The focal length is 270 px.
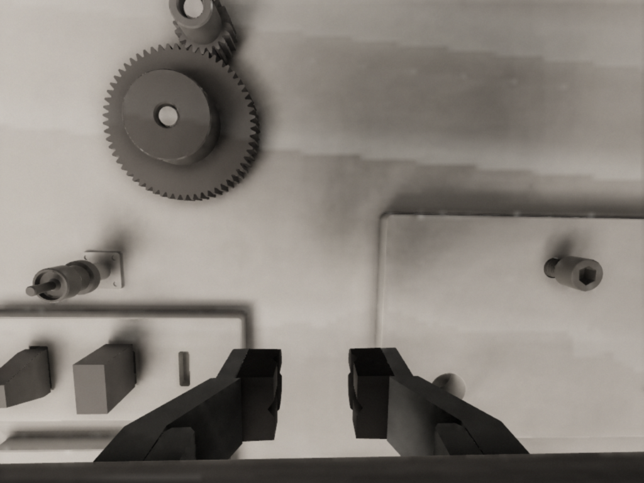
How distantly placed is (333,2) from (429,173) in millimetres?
86

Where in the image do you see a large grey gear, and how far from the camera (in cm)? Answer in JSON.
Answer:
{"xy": [144, 142], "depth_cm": 10.2}

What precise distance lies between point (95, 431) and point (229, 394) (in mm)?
131

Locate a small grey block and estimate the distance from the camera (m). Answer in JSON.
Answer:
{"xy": [108, 369], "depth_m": 0.108}

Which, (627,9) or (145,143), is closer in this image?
(145,143)

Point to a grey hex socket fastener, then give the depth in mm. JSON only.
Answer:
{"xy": [582, 273], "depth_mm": 110}

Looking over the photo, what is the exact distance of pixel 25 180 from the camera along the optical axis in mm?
122

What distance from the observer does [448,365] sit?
0.12m

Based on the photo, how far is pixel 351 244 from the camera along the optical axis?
13.0 centimetres

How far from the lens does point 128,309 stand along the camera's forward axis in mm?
129

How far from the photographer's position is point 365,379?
69mm

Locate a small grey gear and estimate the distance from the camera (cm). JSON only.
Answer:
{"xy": [205, 34], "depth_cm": 10.3}

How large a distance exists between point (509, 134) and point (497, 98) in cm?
1.8

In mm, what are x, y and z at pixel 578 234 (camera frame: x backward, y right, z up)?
(-119, 114, 3)

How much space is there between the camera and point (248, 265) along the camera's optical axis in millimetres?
129

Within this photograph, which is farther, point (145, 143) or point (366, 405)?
point (145, 143)

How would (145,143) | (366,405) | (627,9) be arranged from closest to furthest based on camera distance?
(366,405) → (145,143) → (627,9)

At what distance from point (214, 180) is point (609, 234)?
6.89 inches

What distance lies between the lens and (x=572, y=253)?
120 millimetres

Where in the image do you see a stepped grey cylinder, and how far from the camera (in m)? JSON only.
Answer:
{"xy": [58, 283], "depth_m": 0.102}

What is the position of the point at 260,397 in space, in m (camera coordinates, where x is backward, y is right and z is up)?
(-0.069, -0.016, -0.040)

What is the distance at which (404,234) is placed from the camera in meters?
0.12
